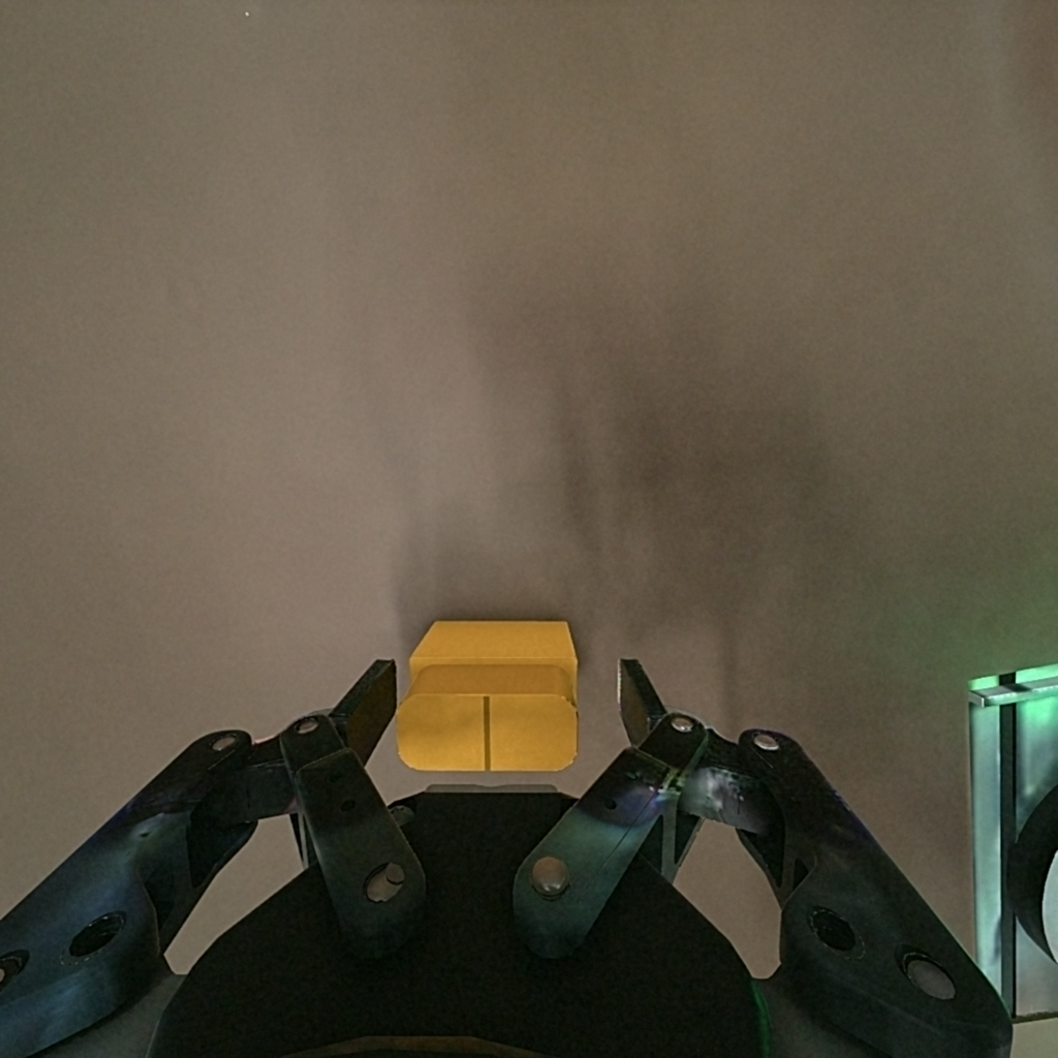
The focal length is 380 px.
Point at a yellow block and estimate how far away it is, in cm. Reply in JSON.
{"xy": [484, 675], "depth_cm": 13.5}
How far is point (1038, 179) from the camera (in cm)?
15.2
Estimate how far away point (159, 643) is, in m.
0.182
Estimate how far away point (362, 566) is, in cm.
17.6
